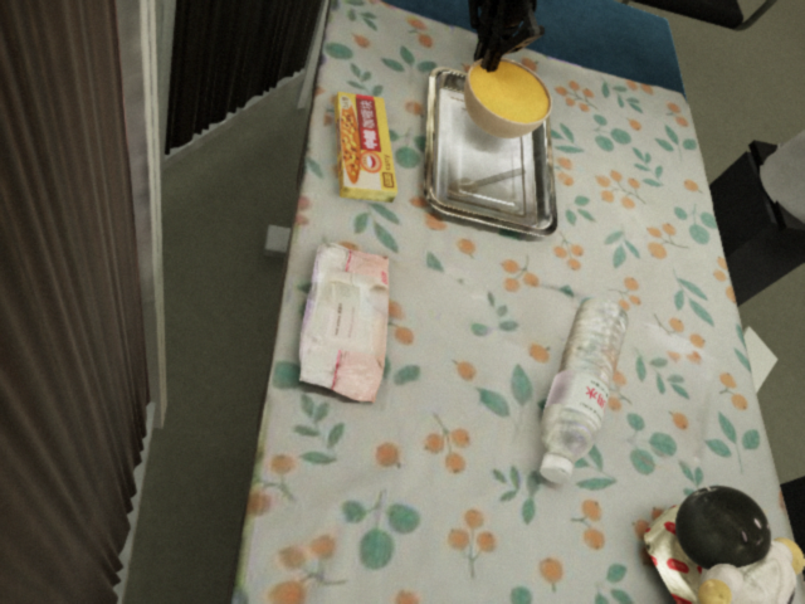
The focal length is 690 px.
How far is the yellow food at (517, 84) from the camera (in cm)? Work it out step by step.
Real size ≈ 7.6 cm
Opposite edges: (495, 73), (548, 99)
Size in pixels = sqrt((548 - 495)^2 + (99 - 73)^2) = 59 px
Depth = focal length * real size / size in pixels = 690 * 7.6 / 59 = 88.9 cm
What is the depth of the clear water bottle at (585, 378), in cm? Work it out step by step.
Real size ≈ 5.6 cm
Opposite edges: (558, 369), (609, 387)
Size in pixels = sqrt((609 - 558)^2 + (387 - 369)^2) = 54 px
Depth = focal length * real size / size in pixels = 690 * 5.6 / 54 = 71.6 cm
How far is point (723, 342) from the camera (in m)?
0.887
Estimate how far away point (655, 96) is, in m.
1.104
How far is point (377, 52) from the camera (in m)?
0.953
